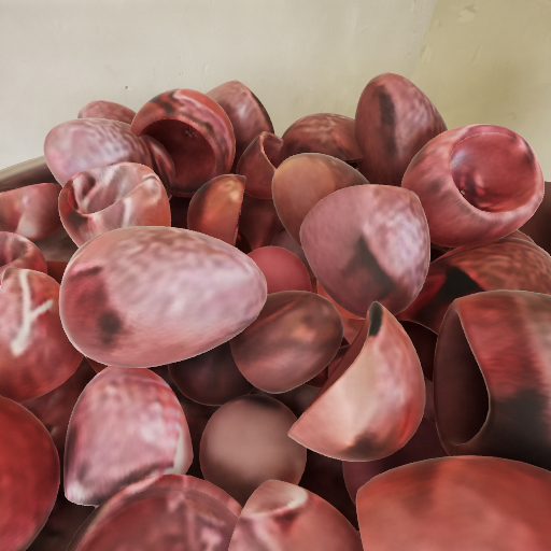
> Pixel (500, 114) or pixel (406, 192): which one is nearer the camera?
pixel (406, 192)
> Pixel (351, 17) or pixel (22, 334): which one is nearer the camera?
pixel (22, 334)
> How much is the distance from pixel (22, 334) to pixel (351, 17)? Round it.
roughly 119 cm
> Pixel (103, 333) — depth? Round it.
roughly 8 cm
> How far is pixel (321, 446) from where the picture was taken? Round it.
roughly 8 cm
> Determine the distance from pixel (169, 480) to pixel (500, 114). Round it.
roughly 170 cm
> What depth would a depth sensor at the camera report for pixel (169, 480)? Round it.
roughly 8 cm
